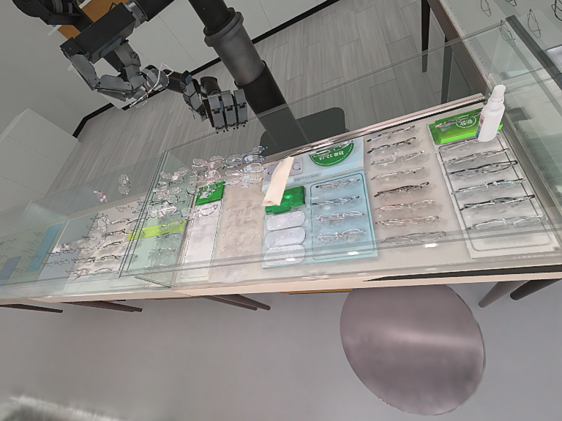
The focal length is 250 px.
Q1. Can you tell how far the silver folded eyeglasses at x=257, y=180 is from the camera?
A1. About 69.6 cm.

Q2. Give me the depth of the grey disc at x=410, y=345.
A2. About 68.7 cm.

Q3. Straight-line distance, the beige cleaning cloth at x=276, y=183 to the grey disc at x=410, y=345?
A3. About 57.9 cm.

Q4. Work out whether the beige cleaning cloth at x=276, y=183 or the surface at x=78, y=26 is the more distant one.
A4. The surface at x=78, y=26.

Q5. Do you think the surface at x=126, y=87 or the surface at x=369, y=350 is closer to the camera?
A5. The surface at x=126, y=87.

Q6. Distance of the surface at x=222, y=166 from the lens?
A6. About 79.8 cm.

